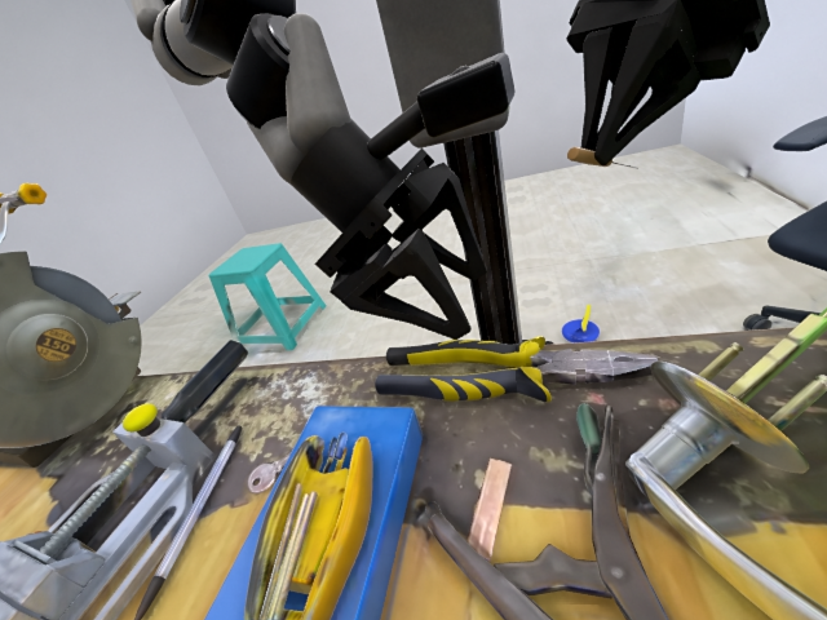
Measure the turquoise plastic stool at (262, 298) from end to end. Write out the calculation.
True size ≈ 58.1 cm
Opposite edges: (231, 255), (296, 345)
Apparent size = √((296 - 231)² + (345 - 255)²) = 111 px
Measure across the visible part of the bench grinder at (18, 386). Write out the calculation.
True size ≈ 20.4 cm
Opposite edges: (18, 251), (18, 465)
Apparent size = 465 - 251 = 214 px
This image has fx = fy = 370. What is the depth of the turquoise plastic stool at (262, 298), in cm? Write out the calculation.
Depth = focal length · true size / apparent size = 370 · 58.1 / 111 = 193.7 cm
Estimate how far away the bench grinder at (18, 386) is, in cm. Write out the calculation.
Depth = focal length · true size / apparent size = 370 · 20.4 / 214 = 35.3 cm
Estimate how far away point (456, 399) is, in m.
0.281
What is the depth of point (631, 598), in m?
0.158
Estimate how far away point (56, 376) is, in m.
0.334
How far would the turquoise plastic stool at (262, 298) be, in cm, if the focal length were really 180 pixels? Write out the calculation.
Depth = focal length · true size / apparent size = 180 · 58.1 / 111 = 94.2 cm
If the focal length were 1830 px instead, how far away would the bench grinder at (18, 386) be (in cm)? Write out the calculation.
Depth = focal length · true size / apparent size = 1830 · 20.4 / 214 = 174.4 cm
